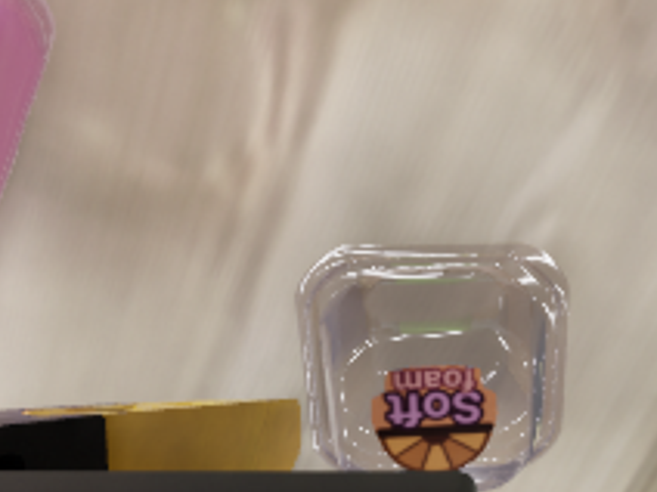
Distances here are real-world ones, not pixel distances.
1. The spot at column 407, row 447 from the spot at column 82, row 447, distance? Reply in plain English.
Straight-line distance, the spot at column 407, row 447 to the spot at column 82, row 447: 3 inches.
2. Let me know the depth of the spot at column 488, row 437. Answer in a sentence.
The distance between the camera and the spot at column 488, row 437 comes out to 5 inches.
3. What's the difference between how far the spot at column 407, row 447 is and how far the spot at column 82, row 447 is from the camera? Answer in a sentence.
Relative to the spot at column 82, row 447, the spot at column 407, row 447 is further back by 2 inches.
